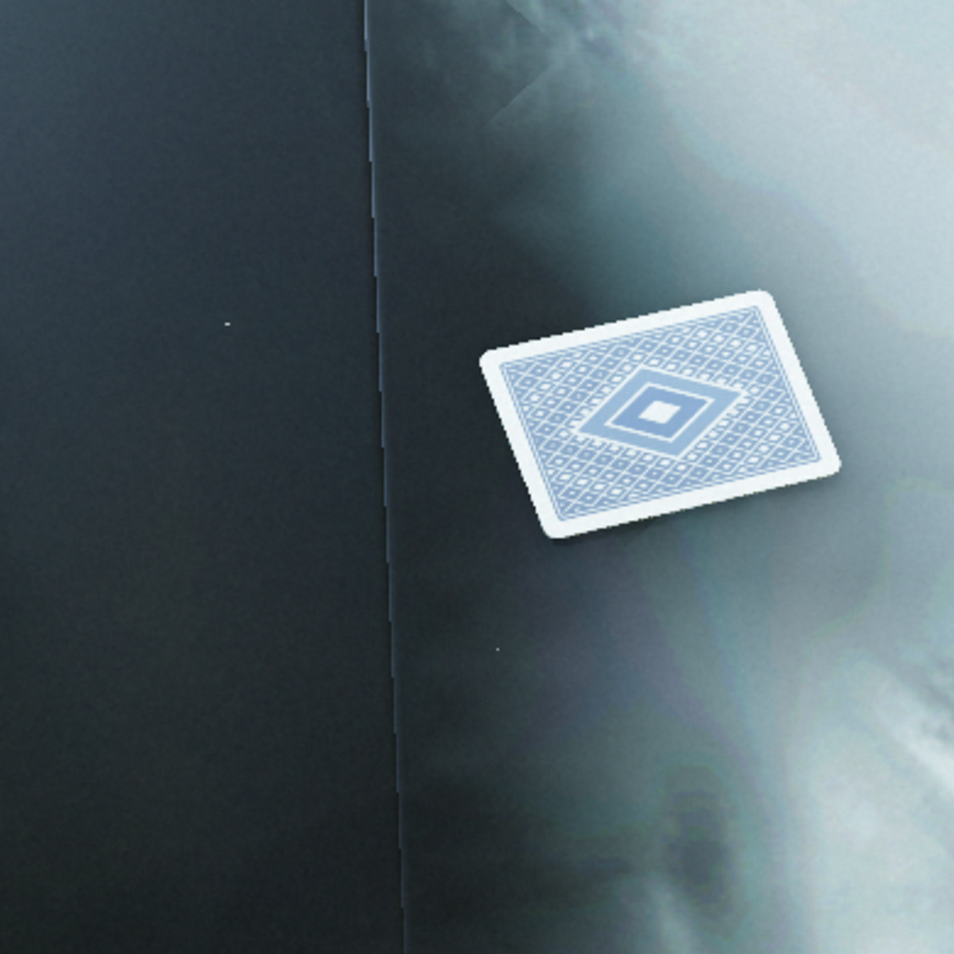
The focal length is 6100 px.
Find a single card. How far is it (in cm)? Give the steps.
Position in the image: (708, 385)
Opposite edges: (512, 447), (806, 379)
Span in pixels = √((806 − 512)² + (447 − 379)²) = 302 px
Actual span ≈ 8.9 cm
Depth = focal length × actual span / span in pixels = 6100 × 8.9 / 302 = 179.8 cm
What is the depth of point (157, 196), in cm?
176.4
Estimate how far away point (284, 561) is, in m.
1.70
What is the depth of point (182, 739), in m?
1.67
